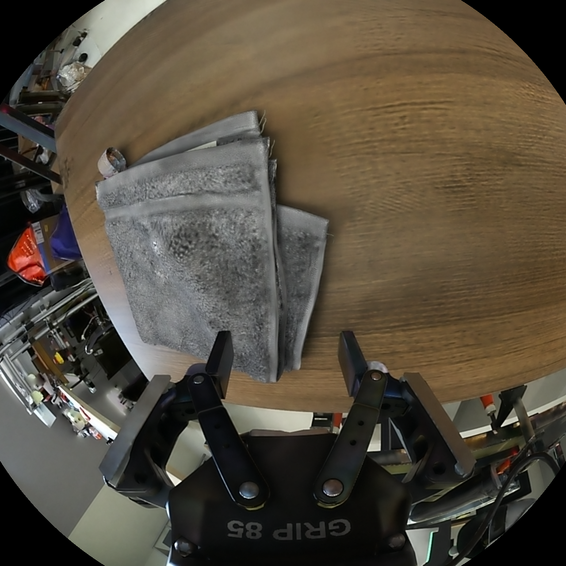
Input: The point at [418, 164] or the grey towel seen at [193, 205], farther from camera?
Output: the grey towel seen at [193, 205]
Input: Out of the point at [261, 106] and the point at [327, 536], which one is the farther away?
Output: the point at [261, 106]
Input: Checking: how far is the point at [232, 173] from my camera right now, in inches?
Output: 4.6 inches
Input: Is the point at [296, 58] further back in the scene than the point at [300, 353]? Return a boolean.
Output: false
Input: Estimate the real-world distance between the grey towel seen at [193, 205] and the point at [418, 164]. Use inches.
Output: 5.4 inches
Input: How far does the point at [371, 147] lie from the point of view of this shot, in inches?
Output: 4.3 inches
